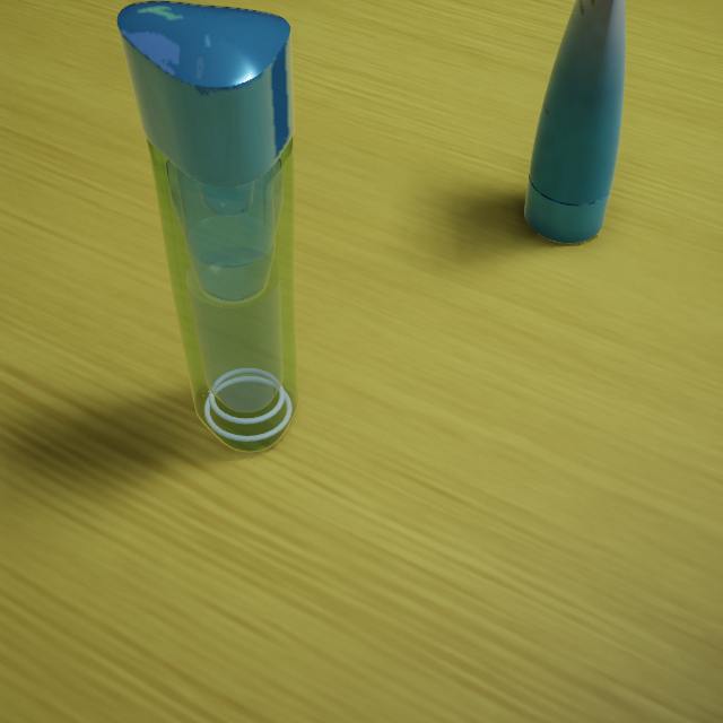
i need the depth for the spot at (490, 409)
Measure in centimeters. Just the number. 35.3
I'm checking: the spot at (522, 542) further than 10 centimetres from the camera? Yes
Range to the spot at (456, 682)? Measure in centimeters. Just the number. 28.3
